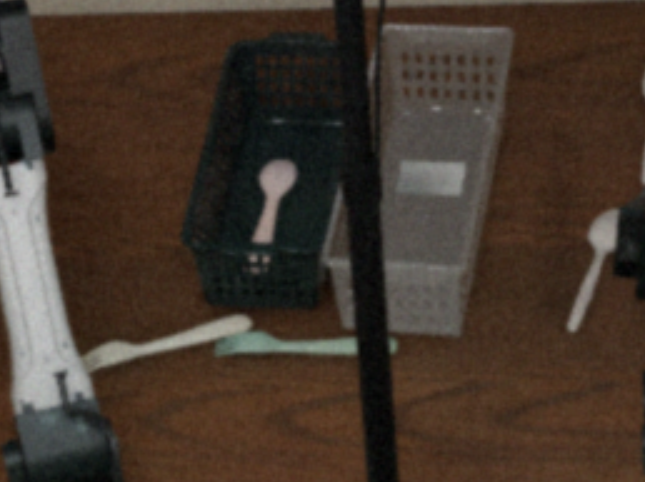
Please estimate how far the dark plastic basket located at (281, 141) lies from the mint green fork located at (258, 343). I need it in metres. Tell me briefly.
Roughly 0.28 m in a straight line.
is the mint green fork located at (258, 343) further away than 2 m from cam
Return a boolean.
true
In this picture, how far from the camera is the dark plastic basket located at (281, 141)? I need it in metres. Tell me briefly.
The dark plastic basket located at (281, 141) sits about 3.25 m away.
How far back from the lens is the point at (328, 268)? I need it in metres. Tell me briefly.
3.12 m or so.
I want to know how far the point at (511, 248) is from the camera. I need it in metres. Tell me briefly.
3.12 m, roughly.
Which is further off, the point at (161, 8) or the point at (521, 450)? Tell me briefly.
The farther one is the point at (161, 8).
Estimate how far from the lens the point at (53, 28) is. I need it in metres. Tell me briefly.
3.41 m, roughly.
